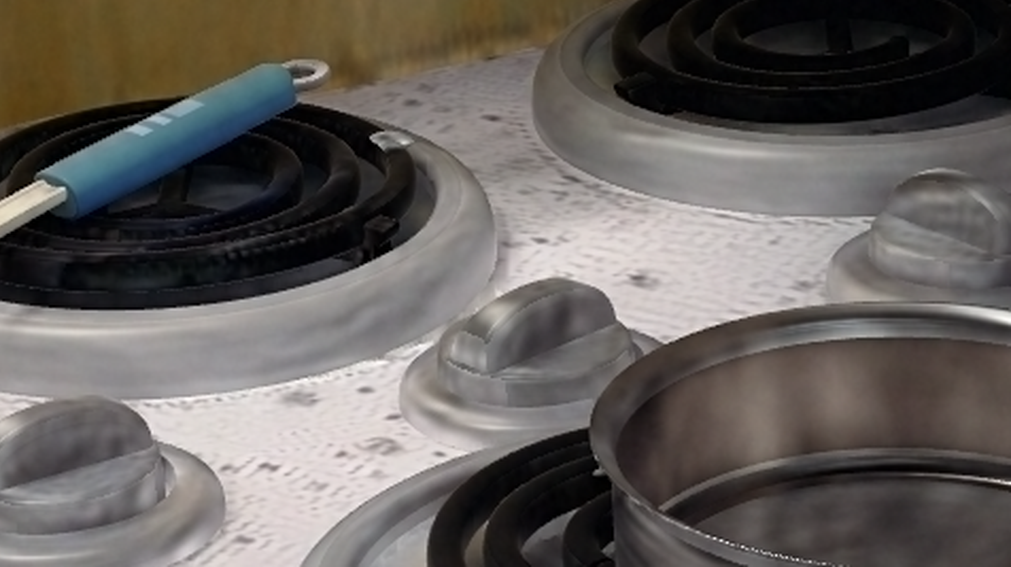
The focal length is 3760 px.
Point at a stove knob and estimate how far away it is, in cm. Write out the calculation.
Pixel: (557, 364)
Endpoints: (437, 364), (626, 327)
Size in the image = √((626 - 437)² + (364 - 327)²) = 193 px
Physical size ≈ 3.6 cm
Depth = focal length · physical size / size in the image = 3760 · 3.6 / 193 = 70.1 cm
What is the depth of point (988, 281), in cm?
72.2
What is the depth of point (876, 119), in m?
0.798
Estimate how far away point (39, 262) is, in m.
0.731
